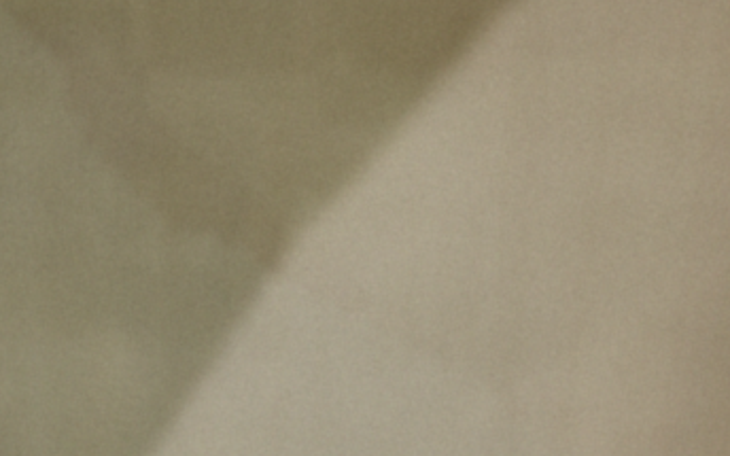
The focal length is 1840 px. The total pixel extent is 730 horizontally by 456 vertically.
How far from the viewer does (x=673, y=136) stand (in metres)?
0.136

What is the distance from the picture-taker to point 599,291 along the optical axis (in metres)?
0.138

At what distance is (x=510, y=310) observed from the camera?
133mm

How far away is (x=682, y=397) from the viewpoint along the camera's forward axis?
0.495 ft

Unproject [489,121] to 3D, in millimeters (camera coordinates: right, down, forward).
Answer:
(8, -7, 123)

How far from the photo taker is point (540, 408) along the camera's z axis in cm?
14.0

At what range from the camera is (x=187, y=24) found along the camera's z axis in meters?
0.105

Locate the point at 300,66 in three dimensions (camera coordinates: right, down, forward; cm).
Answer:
(-0.4, -1.0, 11.1)

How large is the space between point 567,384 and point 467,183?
0.024 m

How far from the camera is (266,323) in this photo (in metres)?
0.118

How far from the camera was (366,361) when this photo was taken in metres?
0.126

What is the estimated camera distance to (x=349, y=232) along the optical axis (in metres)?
0.119

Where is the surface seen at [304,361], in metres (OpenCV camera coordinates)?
(-0.004, 0.009, 0.122)
